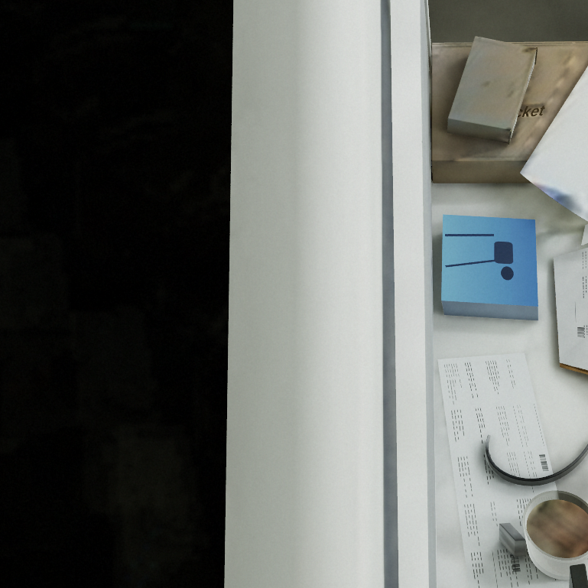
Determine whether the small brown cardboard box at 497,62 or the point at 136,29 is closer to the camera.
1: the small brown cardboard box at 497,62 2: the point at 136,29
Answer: 1
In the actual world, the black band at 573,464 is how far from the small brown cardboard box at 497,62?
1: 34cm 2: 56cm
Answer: 2
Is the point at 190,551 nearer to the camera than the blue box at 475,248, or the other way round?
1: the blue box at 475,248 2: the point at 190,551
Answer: 1
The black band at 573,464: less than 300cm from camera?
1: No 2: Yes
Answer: 1
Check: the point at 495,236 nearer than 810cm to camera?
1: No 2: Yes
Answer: 2
